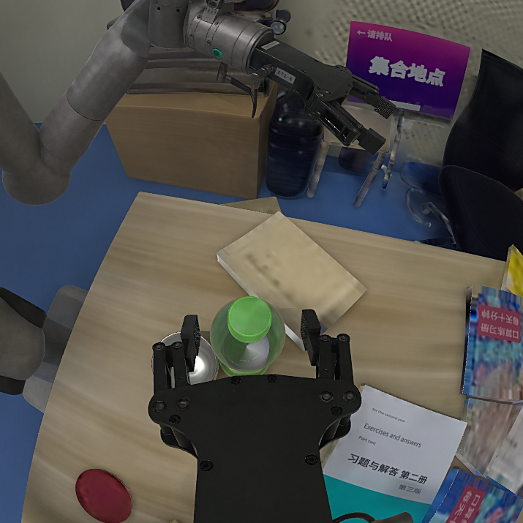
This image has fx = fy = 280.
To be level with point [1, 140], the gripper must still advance 6.1 in.
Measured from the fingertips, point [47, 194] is 16.3 in away.
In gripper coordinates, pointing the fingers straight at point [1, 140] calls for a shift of 12.3 in left and 5.1 in up.
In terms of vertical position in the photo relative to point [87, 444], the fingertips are further up.
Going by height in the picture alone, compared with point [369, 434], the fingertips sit higher.
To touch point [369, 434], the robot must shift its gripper 6.1 in right, 9.0 in down and 0.9 in forward.
